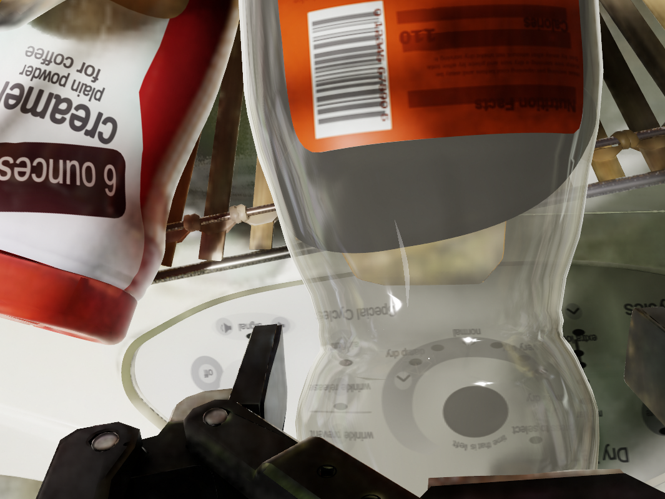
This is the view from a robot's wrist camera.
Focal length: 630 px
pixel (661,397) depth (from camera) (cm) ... 14
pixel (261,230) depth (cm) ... 21
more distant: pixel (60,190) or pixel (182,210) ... pixel (182,210)
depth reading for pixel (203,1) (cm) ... 18
